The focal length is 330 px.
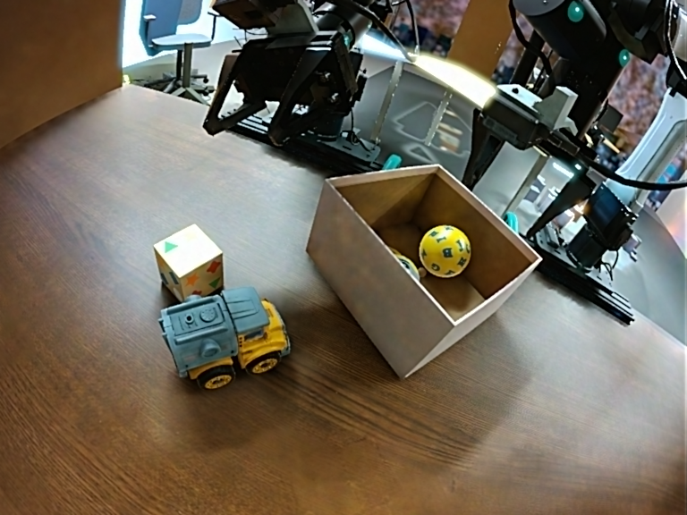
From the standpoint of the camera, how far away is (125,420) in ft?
0.661

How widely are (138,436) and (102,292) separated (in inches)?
6.05

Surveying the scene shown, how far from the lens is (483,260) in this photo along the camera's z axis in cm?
39.3

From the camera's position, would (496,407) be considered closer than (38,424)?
No

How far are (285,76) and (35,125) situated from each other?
61.4 centimetres

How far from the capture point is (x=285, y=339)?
0.273 meters

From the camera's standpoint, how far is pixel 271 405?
0.252 meters

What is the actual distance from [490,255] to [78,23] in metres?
0.860

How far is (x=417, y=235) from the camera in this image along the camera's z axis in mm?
459

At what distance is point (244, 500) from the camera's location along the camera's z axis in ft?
0.626

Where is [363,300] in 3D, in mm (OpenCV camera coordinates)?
(19, 42, 314)

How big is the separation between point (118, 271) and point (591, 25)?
484 millimetres

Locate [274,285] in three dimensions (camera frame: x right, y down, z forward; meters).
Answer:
(-0.073, 0.030, 0.339)

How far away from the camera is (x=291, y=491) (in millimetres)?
205

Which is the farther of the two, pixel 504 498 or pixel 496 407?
pixel 496 407

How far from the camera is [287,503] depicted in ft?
0.648

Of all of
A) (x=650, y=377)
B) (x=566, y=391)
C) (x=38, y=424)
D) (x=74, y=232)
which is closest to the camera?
(x=38, y=424)
